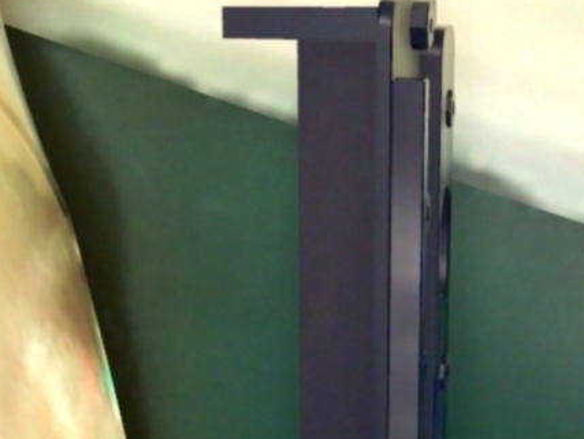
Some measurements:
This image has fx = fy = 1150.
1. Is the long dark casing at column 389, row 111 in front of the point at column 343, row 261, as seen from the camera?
yes
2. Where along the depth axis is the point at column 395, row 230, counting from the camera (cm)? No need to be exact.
18 cm
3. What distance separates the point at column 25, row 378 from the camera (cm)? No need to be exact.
24 cm
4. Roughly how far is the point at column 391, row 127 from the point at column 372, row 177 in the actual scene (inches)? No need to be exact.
2 in
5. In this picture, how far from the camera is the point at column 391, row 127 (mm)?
177 mm
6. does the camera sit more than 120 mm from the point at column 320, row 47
yes
